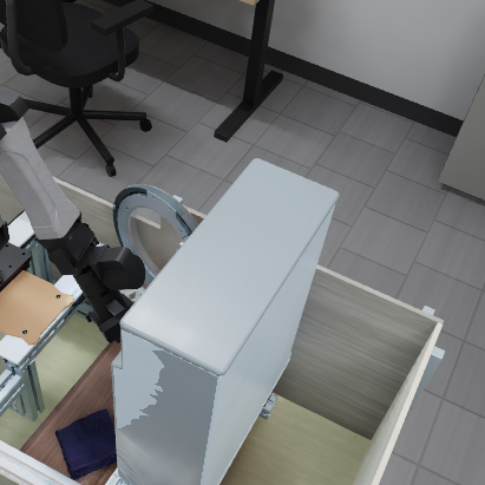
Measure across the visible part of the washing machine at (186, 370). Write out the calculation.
True span ≈ 55.9 cm
Edges: (124, 480), (298, 175)
Span in pixels = sqrt((298 - 124)^2 + (480 - 175)^2) = 351 px
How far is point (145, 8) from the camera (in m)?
2.508
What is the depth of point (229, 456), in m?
1.150
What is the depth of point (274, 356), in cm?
112.5
